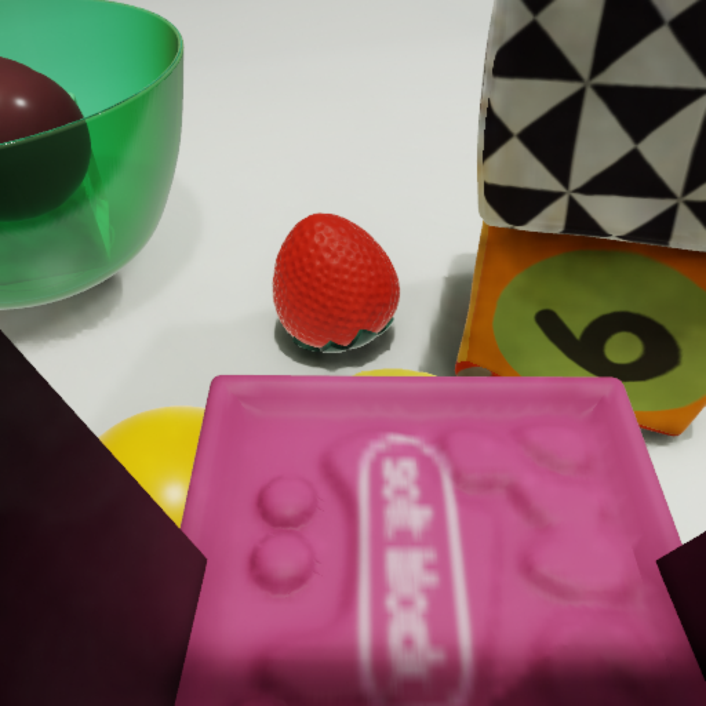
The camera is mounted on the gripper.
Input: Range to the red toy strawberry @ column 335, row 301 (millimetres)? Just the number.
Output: 226
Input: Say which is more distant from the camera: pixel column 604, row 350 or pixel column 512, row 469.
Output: pixel column 604, row 350
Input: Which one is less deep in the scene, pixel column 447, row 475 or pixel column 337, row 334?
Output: pixel column 447, row 475
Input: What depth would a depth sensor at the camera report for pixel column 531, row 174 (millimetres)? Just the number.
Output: 160
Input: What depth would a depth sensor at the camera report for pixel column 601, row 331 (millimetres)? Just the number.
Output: 200
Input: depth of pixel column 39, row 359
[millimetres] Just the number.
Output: 252
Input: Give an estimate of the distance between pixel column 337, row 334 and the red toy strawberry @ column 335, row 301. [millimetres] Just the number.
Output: 13
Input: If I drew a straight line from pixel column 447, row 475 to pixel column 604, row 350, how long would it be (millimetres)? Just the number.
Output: 141
